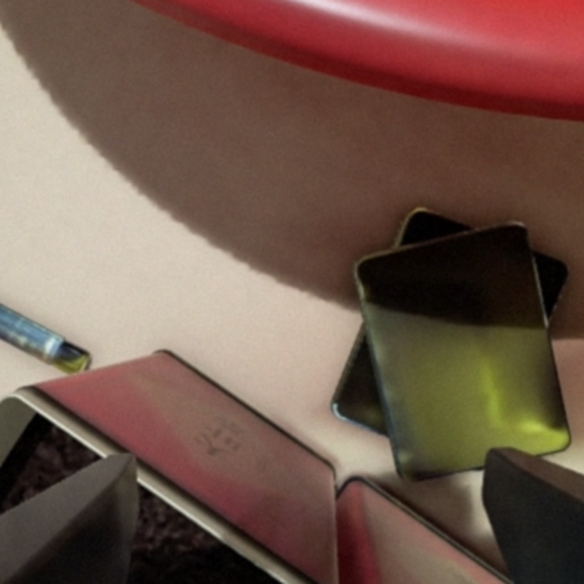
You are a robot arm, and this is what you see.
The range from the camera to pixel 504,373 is 33.4 centimetres.
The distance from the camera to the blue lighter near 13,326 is 36.1 centimetres.
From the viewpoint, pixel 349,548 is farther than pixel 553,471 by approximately 17.1 centimetres.
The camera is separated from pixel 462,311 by 33.6 centimetres.
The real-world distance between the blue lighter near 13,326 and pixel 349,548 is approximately 22.5 centimetres.
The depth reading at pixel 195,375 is 35.2 centimetres.
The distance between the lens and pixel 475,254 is 33.7 centimetres.
